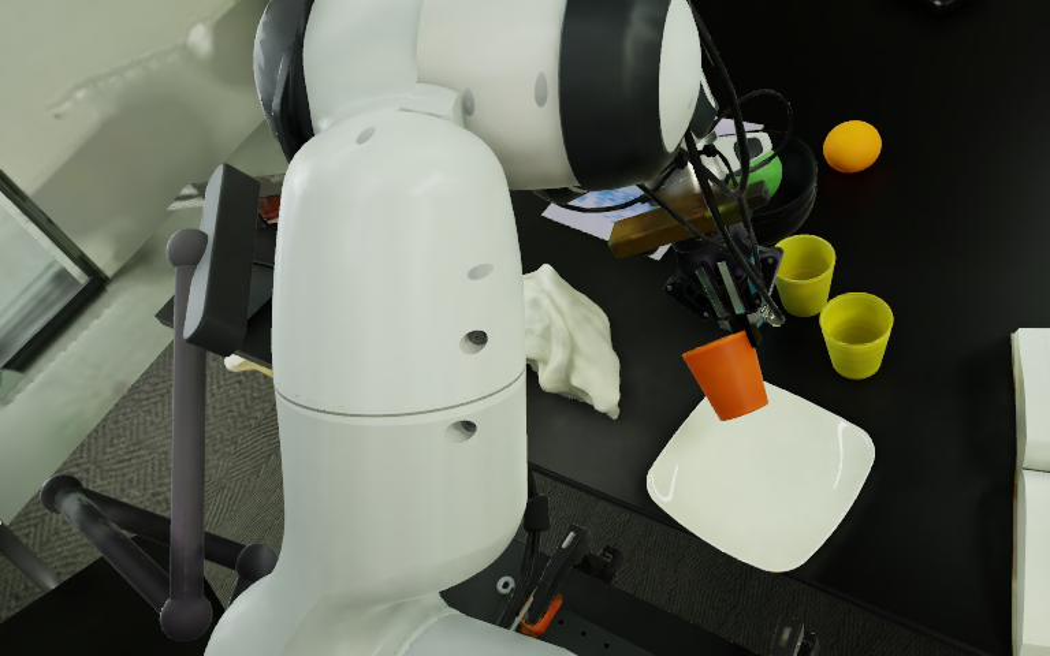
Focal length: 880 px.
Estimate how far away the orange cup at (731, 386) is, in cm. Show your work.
Physical span ≈ 8.3 cm
Opposite edges: (714, 341), (743, 415)
Span in pixels = √((743 − 714)² + (415 − 341)²) = 79 px
Depth = focal length × physical span / span in pixels = 880 × 8.3 / 79 = 92.5 cm
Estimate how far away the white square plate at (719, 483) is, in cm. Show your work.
Physical span ≈ 20.9 cm
Opposite edges: (682, 424), (841, 520)
Span in pixels = √((841 − 682)² + (520 − 424)²) = 186 px
Depth = focal length × physical span / span in pixels = 880 × 20.9 / 186 = 98.9 cm
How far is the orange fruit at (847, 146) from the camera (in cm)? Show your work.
Physical span ≈ 7.7 cm
Opposite edges: (823, 146), (881, 146)
Span in pixels = 881 − 823 = 58 px
Depth = focal length × physical span / span in pixels = 880 × 7.7 / 58 = 116.8 cm
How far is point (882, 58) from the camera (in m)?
1.381
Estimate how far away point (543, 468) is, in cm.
109.3
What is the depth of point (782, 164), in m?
1.231
